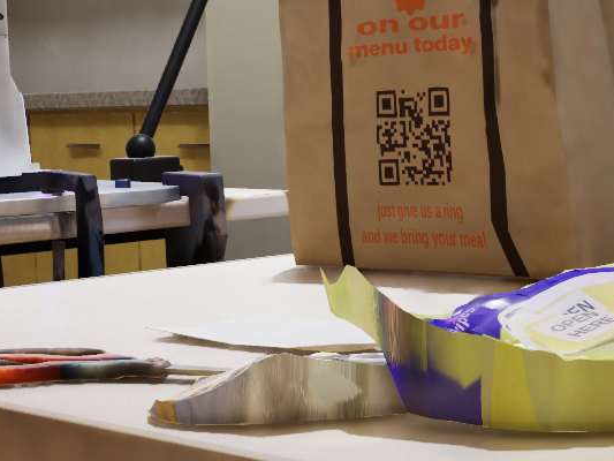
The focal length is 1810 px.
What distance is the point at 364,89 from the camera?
1388 mm

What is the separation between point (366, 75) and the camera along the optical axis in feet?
4.547

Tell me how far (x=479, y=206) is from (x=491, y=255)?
1.42 inches

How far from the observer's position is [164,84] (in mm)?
2132

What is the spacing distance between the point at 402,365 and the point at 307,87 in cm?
68.8

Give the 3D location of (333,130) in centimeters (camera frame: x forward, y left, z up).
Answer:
(141.5, -2.1, 7.8)

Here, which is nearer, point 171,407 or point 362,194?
point 171,407

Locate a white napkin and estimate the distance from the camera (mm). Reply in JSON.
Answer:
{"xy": [326, 332], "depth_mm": 1053}

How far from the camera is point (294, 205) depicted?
1453mm

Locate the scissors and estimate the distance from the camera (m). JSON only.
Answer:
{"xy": [37, 369], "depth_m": 0.914}

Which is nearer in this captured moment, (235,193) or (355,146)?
(355,146)

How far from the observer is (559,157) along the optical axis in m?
1.249

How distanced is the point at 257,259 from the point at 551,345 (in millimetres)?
780

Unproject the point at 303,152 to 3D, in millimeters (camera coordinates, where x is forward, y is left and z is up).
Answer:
(1441, 3, 62)

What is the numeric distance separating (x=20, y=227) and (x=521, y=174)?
1.997 feet

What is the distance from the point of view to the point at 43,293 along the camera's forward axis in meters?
1.335

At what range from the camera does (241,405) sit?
780 mm

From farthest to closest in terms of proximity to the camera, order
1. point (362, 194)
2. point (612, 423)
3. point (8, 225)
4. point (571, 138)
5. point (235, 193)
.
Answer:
1. point (235, 193)
2. point (8, 225)
3. point (362, 194)
4. point (571, 138)
5. point (612, 423)

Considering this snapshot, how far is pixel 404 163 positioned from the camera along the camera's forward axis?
1.361m
